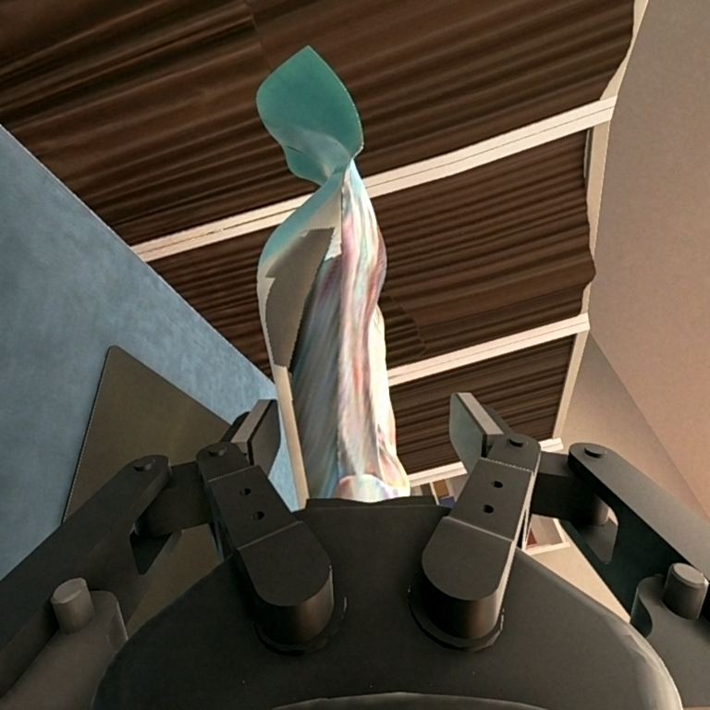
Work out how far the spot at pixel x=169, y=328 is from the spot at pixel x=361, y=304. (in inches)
13.9 inches
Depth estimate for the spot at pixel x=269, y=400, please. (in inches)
5.6 inches
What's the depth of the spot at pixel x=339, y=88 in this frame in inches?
3.2 inches
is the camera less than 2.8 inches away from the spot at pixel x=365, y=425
nope
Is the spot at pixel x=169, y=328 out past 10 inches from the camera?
yep
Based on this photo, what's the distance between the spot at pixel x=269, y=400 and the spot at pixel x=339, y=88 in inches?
4.1 inches
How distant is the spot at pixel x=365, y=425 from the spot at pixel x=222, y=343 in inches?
17.1 inches
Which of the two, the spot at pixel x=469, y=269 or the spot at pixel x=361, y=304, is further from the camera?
the spot at pixel x=469, y=269
